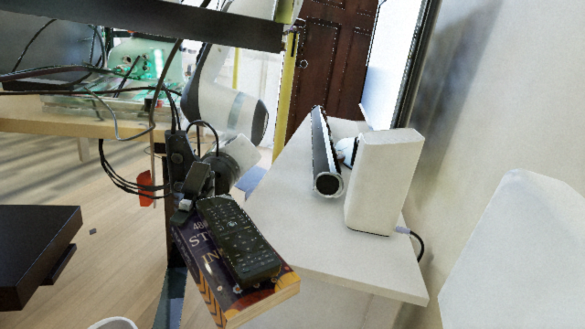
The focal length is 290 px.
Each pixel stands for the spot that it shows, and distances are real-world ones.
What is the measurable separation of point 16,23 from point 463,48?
3.749 feet

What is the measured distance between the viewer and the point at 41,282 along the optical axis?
0.942 meters

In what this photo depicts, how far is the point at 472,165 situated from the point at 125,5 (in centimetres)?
51.4

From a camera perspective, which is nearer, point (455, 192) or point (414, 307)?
point (455, 192)

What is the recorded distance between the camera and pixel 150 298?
43.09 inches

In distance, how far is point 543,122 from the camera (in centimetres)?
33.0

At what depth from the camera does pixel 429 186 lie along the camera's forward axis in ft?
2.187

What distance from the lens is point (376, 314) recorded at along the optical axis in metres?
0.506

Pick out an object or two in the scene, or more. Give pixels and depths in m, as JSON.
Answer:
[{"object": "yellow post", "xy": [278, 146], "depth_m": 1.697}, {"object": "black sound bar", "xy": [323, 157], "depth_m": 0.759}, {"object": "black remote control", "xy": [242, 258], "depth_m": 0.340}, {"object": "white router", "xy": [387, 165], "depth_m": 0.530}]

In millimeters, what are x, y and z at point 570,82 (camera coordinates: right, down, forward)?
(293, -86, 302)

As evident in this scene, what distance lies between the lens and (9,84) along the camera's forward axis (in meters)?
0.684

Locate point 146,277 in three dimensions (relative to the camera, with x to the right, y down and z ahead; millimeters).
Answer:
(-601, 465, 1181)

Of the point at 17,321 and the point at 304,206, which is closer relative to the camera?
the point at 304,206

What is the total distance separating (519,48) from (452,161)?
0.719ft

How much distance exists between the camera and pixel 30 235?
0.977m

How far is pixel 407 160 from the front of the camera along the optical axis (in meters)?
0.521

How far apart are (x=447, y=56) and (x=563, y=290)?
2.669 ft

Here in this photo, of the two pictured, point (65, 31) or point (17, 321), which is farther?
point (17, 321)
